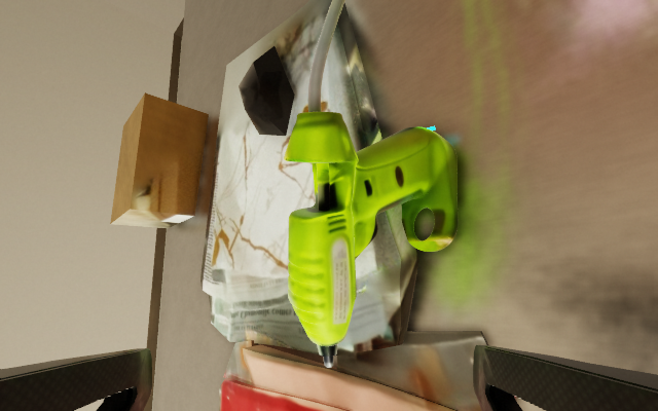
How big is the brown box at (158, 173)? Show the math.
True span ≈ 26.8 cm
Endpoints: (151, 226), (168, 100)
Span in the image = √((168 − 151)² + (226 − 100)²) = 127 px
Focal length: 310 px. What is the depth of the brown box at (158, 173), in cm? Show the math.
Depth = focal length × true span / span in the image = 310 × 26.8 / 127 = 65.4 cm
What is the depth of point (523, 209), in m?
0.21
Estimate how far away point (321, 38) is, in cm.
18.1
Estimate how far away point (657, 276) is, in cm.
16.2
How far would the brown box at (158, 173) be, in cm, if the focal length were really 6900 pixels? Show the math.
Depth = focal length × true span / span in the image = 6900 × 26.8 / 127 = 1456.1 cm
